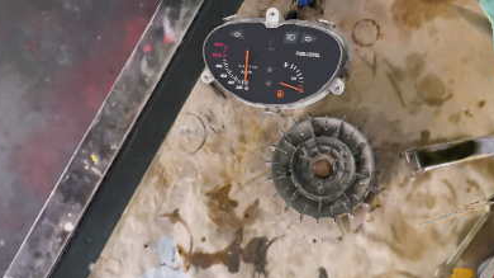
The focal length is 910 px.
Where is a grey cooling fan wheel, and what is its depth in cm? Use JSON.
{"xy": [331, 159], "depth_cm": 113.9}
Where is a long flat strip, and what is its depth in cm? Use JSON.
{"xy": [466, 149], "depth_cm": 116.9}
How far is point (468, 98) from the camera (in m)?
1.174
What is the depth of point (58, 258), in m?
1.171
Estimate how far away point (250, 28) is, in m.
1.119
